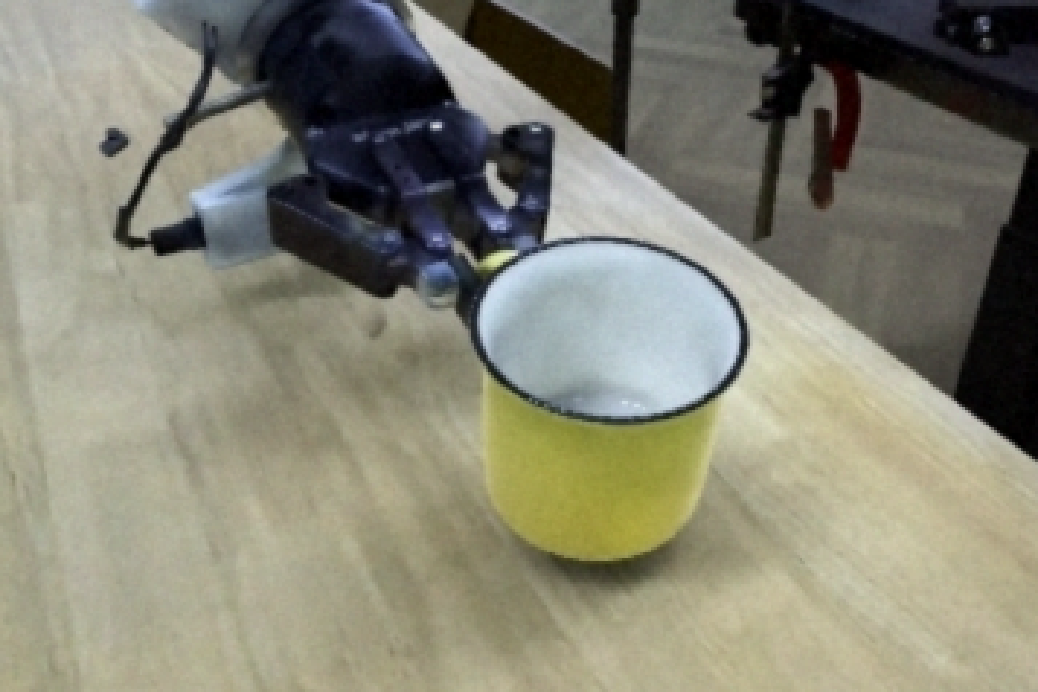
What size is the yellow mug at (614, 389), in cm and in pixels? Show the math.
True span ~ 11.9 cm
Edges: (597, 235), (634, 555)
Apparent span = sqrt((634 - 597)**2 + (555 - 235)**2) = 322 px
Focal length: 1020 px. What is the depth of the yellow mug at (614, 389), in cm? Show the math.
Depth = focal length * true span / apparent span = 1020 * 11.9 / 322 = 37.7 cm
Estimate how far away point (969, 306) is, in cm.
202.5
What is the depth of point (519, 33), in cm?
204.5
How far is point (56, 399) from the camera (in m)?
0.46
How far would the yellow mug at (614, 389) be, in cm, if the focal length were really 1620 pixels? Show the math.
Depth = focal length * true span / apparent span = 1620 * 11.9 / 322 = 59.9 cm
